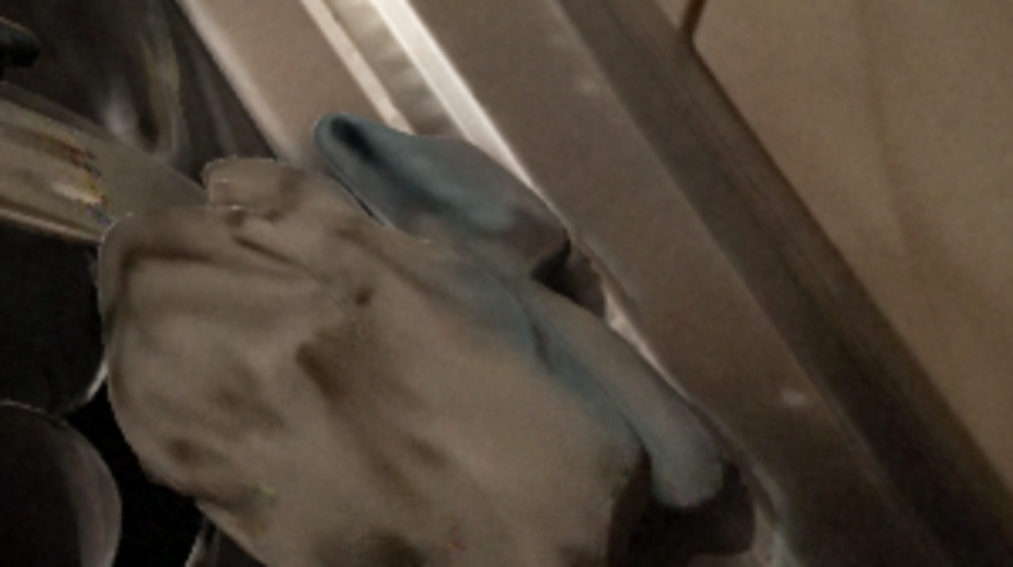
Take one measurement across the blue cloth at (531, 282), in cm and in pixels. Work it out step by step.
Physical size: about 17.6 cm
Edges: (376, 121), (725, 482)
Size in the image = sqrt((725 - 376)^2 + (482 - 121)^2) = 502 px
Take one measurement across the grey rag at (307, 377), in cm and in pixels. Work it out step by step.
Physical size: about 19.6 cm
Edges: (98, 254), (624, 563)
Size in the image = sqrt((624 - 98)^2 + (563 - 254)^2) = 610 px
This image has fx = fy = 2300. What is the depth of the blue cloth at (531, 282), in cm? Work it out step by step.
Depth = focal length * physical size / size in the image = 2300 * 17.6 / 502 = 80.6 cm
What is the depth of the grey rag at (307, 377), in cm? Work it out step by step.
Depth = focal length * physical size / size in the image = 2300 * 19.6 / 610 = 73.9 cm
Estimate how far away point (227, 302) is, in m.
0.735
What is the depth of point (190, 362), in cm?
72.6
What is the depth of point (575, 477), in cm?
75.0
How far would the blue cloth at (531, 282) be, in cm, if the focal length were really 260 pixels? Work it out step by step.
Depth = focal length * physical size / size in the image = 260 * 17.6 / 502 = 9.1 cm
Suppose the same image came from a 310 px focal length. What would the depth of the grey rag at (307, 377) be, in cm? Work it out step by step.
Depth = focal length * physical size / size in the image = 310 * 19.6 / 610 = 10.0 cm
